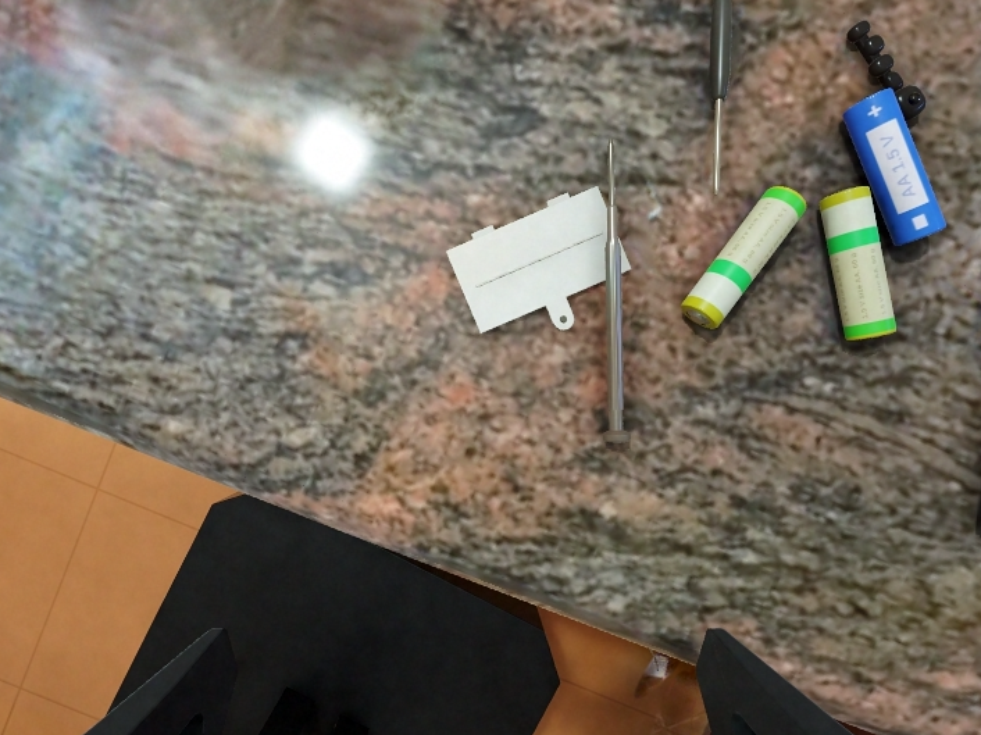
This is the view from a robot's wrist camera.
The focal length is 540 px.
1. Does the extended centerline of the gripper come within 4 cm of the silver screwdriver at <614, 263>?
no
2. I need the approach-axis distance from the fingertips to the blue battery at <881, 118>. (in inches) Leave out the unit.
4.7
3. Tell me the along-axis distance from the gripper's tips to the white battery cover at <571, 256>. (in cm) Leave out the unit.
11.3
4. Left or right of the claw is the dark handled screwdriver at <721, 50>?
right
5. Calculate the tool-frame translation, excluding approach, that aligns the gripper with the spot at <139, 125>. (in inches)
left by 4.5; up by 3.9
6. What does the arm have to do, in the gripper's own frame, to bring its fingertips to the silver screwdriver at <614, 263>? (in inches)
right by 2.0; up by 2.2; forward by 4.2
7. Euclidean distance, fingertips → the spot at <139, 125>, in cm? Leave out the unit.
20.3
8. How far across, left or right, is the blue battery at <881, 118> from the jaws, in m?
right by 0.135
